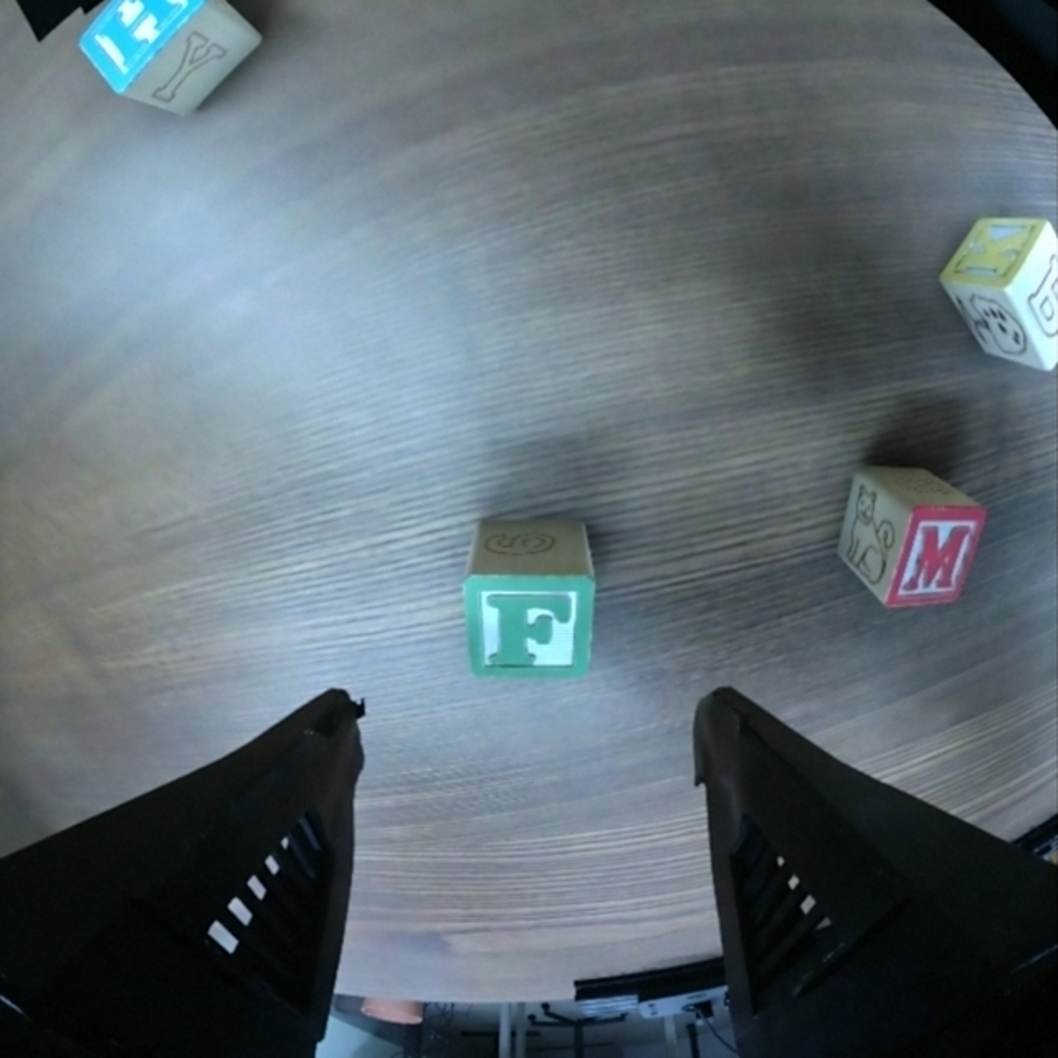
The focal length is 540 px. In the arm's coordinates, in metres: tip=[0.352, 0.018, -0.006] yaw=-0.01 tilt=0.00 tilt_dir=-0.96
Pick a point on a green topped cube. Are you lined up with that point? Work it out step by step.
Green topped cube: at (549, 579)
Where the gripper would land: (531, 621)
Offset right in the image ≈ 0.004 m
Offset up in the image ≈ 0.012 m
Image right, in the arm's axes = (cos(yaw), sin(yaw)) = (cos(-0.01), sin(-0.01)) = (1.000, -0.010)
Image up, in the arm's axes = (-sin(yaw), cos(yaw)) = (0.010, 1.000)
Move = offset right × image right + offset up × image up = 0.004 × (1.000, -0.010) + 0.012 × (0.010, 1.000) = (0.004, 0.012) m
New position = tip + move = (0.352, 0.018) + (0.004, 0.012) = (0.356, 0.030) m
Length of the move = √(0.004² + 0.012²) = 0.013 m
Lined up (within 0.02 m)? 0.013 < 0.02, so yes
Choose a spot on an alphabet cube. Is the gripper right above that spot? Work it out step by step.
Alphabet cube: at (900, 556)
Where the gripper would land: (531, 621)
Offset right in the image ≈ 0.095 m
Offset up in the image ≈ 0.017 m
Image right, in the arm's axes = (cos(yaw), sin(yaw)) = (cos(-0.01), sin(-0.01)) = (1.000, -0.010)
Image up, in the arm's axes = (-sin(yaw), cos(yaw)) = (0.010, 1.000)
Move = offset right × image right + offset up × image up = 0.095 × (1.000, -0.010) + 0.017 × (0.010, 1.000) = (0.095, 0.016) m
New position = tip + move = (0.352, 0.018) + (0.095, 0.016) = (0.447, 0.034) m
Length of the move = √(0.095² + 0.016²) = 0.096 m
Lined up (within 0.02 m)? 0.096 ≥ 0.02, so no
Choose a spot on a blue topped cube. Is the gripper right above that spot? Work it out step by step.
Blue topped cube: at (167, 45)
Where the gripper would land: (531, 621)
Offset right in the image ≈ -0.079 m
Offset up in the image ≈ 0.143 m
Image right, in the arm's axes = (cos(yaw), sin(yaw)) = (cos(-0.01), sin(-0.01)) = (1.000, -0.010)
Image up, in the arm's axes = (-sin(yaw), cos(yaw)) = (0.010, 1.000)
Move = offset right × image right + offset up × image up = -0.079 × (1.000, -0.010) + 0.143 × (0.010, 1.000) = (-0.078, 0.144) m
New position = tip + move = (0.352, 0.018) + (-0.078, 0.144) = (0.274, 0.162) m
Length of the move = √((-0.078)² + 0.144²) = 0.164 m
Lined up (within 0.02 m)? 0.164 ≥ 0.02, so no
